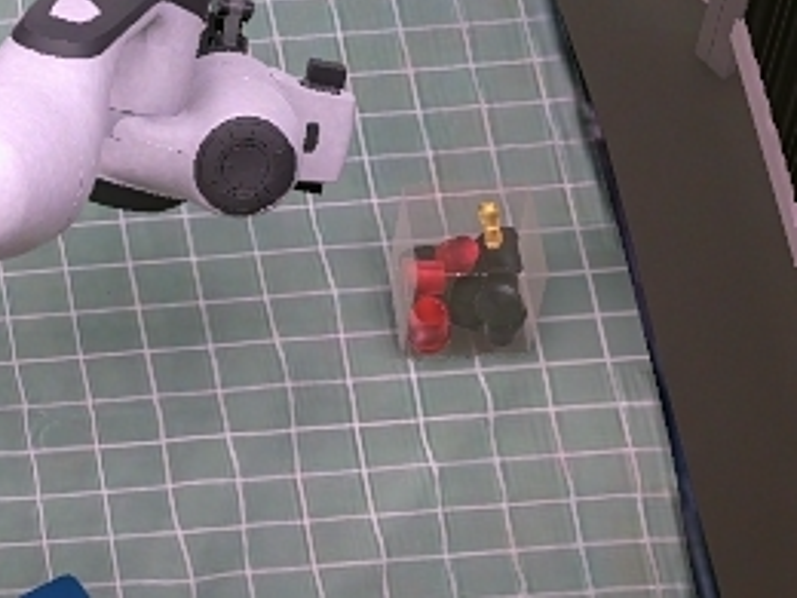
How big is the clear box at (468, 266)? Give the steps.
Physical size ≈ 13.2 cm
Edge pixels: (465, 181), (472, 355)
Size in the image = √((472 - 465)² + (355 - 181)²) = 174 px
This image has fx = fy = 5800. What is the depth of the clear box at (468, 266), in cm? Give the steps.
Depth = focal length × physical size / size in the image = 5800 × 13.2 / 174 = 440.0 cm
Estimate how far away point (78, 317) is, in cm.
425.6
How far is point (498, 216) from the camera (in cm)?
418.8
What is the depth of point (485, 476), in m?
4.185
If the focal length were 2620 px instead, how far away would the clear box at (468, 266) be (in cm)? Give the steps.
Depth = focal length × physical size / size in the image = 2620 × 13.2 / 174 = 198.8 cm
